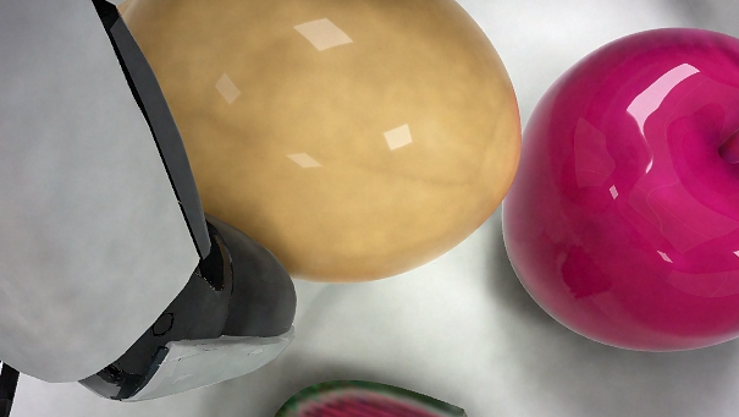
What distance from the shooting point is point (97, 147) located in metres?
0.083

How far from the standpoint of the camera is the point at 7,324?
0.290 ft

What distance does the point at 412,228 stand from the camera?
148mm

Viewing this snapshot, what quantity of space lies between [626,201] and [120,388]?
0.121m

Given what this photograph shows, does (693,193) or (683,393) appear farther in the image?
(683,393)

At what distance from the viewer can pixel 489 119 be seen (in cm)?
15.0

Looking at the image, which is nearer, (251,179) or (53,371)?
(53,371)

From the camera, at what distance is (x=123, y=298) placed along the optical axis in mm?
96

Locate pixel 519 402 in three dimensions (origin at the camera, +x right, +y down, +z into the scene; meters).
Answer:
(0.042, 0.054, 0.233)

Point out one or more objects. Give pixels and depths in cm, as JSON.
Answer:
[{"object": "glossy pink apple", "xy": [661, 254], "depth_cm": 18.8}]

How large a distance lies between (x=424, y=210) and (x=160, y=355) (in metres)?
0.054

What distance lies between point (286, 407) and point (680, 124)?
0.113m

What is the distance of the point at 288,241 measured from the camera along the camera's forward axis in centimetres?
14.7

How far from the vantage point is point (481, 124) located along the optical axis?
148 mm

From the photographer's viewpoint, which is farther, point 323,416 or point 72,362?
point 323,416

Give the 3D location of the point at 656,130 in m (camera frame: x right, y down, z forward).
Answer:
(0.065, -0.018, 0.193)

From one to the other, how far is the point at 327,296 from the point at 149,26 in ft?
0.350

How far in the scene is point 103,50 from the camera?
8.0 centimetres
